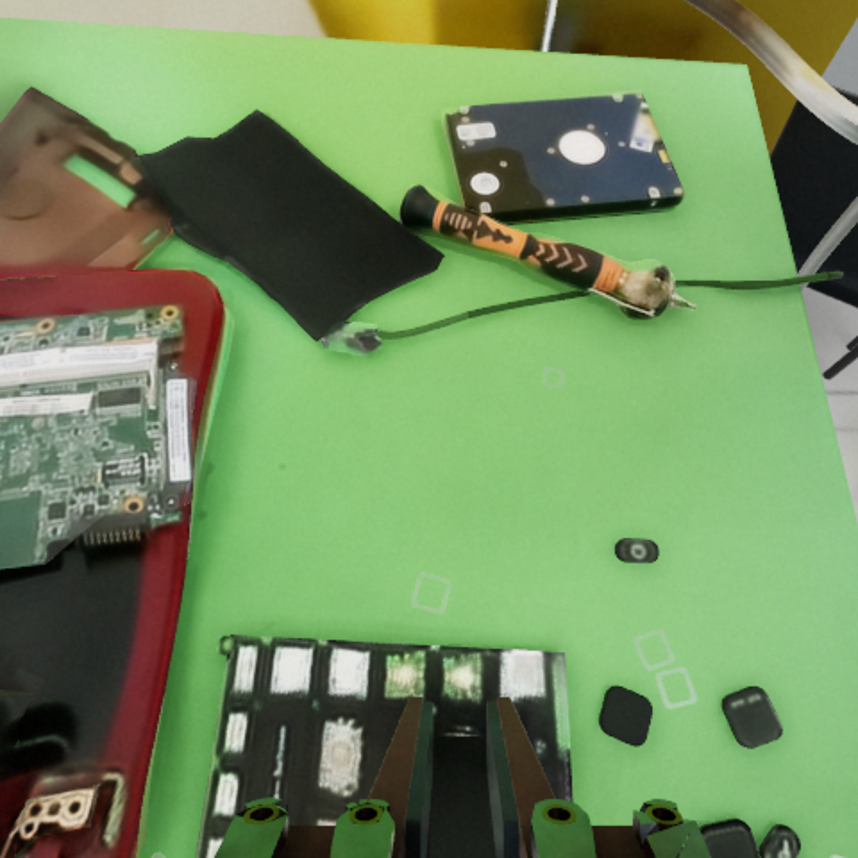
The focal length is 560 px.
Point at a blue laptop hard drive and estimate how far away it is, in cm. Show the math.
Location: (619, 145)
Opposite edges: (452, 169), (666, 149)
Size in pixels = √((666 − 452)² + (169 − 149)²) = 215 px
Real size ≈ 10.5 cm
Depth = focal length × real size ÷ size in pixels = 560 × 10.5 ÷ 215 = 27.3 cm
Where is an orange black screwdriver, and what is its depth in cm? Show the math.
Location: (562, 260)
Opposite edges: (398, 211), (694, 306)
Size in pixels = √((694 − 398)² + (306 − 211)²) = 311 px
Real size ≈ 13.2 cm
Depth = focal length × real size ÷ size in pixels = 560 × 13.2 ÷ 311 = 23.8 cm
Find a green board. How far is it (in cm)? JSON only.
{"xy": [70, 394], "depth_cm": 20.0}
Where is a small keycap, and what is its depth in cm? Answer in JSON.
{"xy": [764, 724], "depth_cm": 17.7}
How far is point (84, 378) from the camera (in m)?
0.201
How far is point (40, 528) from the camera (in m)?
0.183
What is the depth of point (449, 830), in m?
0.156
